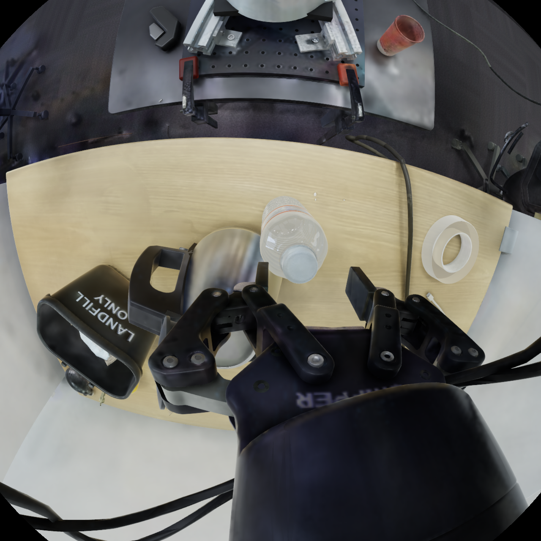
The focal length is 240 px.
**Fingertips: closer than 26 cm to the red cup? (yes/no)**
No

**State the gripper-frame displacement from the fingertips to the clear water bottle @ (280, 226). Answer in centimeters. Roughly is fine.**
The clear water bottle @ (280, 226) is 2 cm left, 2 cm up and 4 cm forward.

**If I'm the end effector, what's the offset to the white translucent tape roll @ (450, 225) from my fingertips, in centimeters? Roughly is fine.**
28 cm right, 1 cm up and 17 cm forward, relative to the hand.

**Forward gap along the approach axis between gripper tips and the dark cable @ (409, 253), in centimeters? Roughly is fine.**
Roughly 18 cm.

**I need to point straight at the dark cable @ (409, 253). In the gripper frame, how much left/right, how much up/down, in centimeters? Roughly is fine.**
The sideways and vertical offset from the gripper's axis to the dark cable @ (409, 253) is 21 cm right and 5 cm down.

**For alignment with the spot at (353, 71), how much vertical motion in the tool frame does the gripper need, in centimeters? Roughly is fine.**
Roughly 24 cm up.

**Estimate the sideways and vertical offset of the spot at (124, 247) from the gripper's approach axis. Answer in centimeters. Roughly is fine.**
The alignment correction needed for the spot at (124, 247) in the gripper's frame is 28 cm left and 5 cm down.

